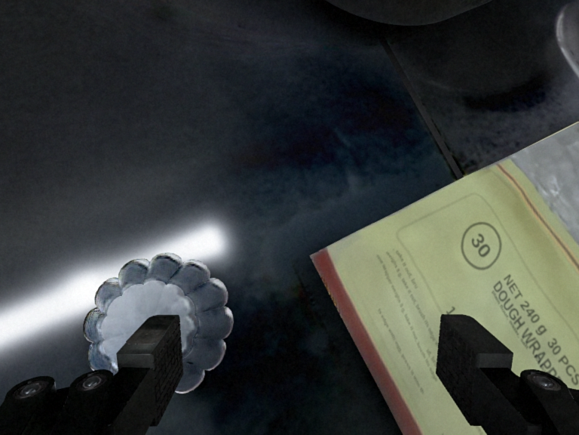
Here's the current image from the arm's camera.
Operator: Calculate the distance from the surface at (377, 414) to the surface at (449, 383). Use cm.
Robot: 9.1
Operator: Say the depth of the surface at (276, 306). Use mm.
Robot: 161
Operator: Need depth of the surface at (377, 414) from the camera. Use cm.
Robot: 15.6
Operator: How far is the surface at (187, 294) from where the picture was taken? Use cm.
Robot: 13.5
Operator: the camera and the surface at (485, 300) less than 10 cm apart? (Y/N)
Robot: N
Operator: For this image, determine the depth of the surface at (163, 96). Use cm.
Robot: 17.7
